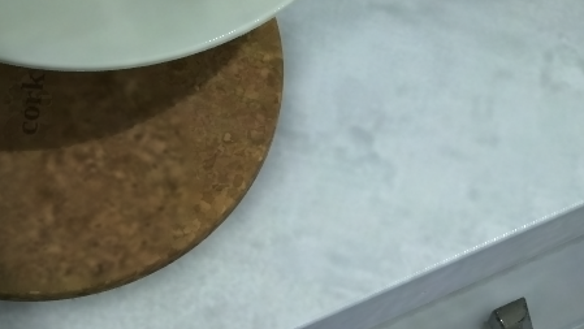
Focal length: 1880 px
From where the picture was taken, the point at (272, 76) is about 71cm away.
Straight-line distance, the point at (89, 22) to the point at (172, 176): 11cm.
The Euclidean distance from the point at (351, 69) to the point at (539, 18) measures 8cm.
